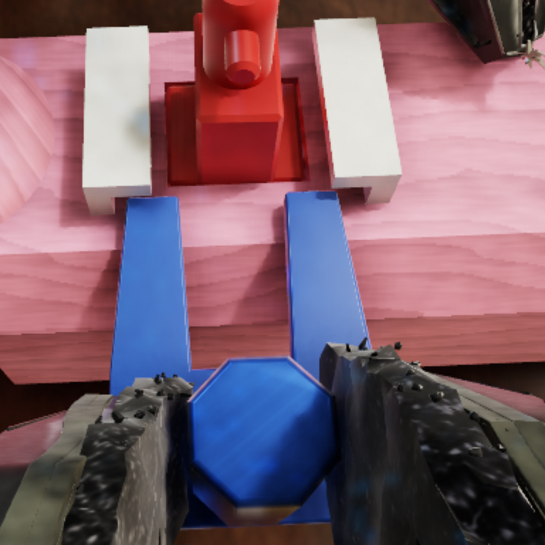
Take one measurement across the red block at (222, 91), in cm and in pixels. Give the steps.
Actual size ≈ 1.8 cm
Endpoints: (166, 94), (296, 89)
Size in the image = √((296 − 166)² + (94 − 89)²) = 130 px
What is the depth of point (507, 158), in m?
0.098
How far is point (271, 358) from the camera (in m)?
0.061
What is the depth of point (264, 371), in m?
0.060
